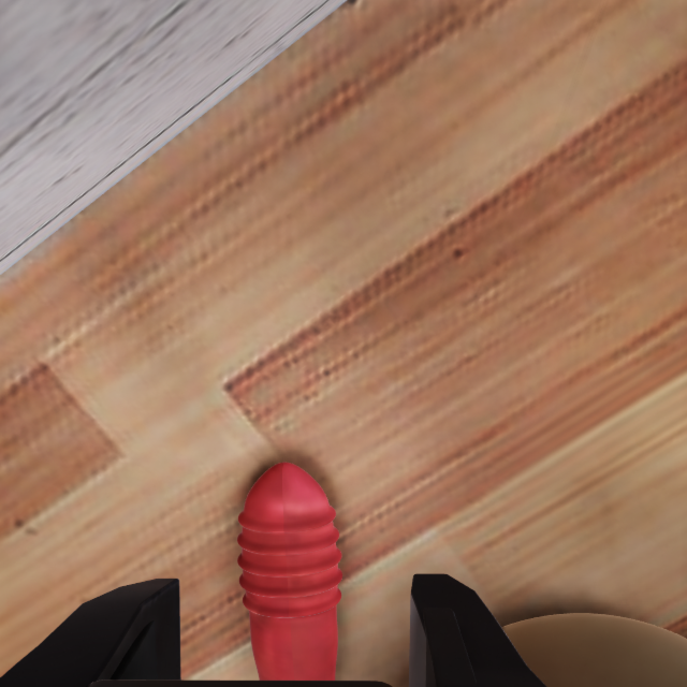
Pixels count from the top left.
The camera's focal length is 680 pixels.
1. To line the hand up with point <130, 426>, how far left or right, and how far up or down? Use cm. Reply in plain English.
Translate 4.2cm left and 2.9cm up.
2. For a straight-on approach to point <578, 204>, what lateral and vertical repositioning does the gripper need first? Use cm. Reply in plain English.
That's 6.1cm right and 8.1cm up.
3. lateral delta fingertips to point <545, 152>
Use cm. Reply in plain English.
5.3cm right, roughly.
4. Point <578, 204>: how far in front of the fingers, along the direction the hand points? Use cm. Reply in plain English.
Still 3.6cm.
5. Report the distance point <130, 426> lies ahead of the fingertips along the gripper's heading. Use cm. Reply in plain English.
Estimated 4.4cm.
6. How much approach distance remains between the fingertips and point <545, 152>? Use cm. Reply in plain English.
Around 3.4cm to go.
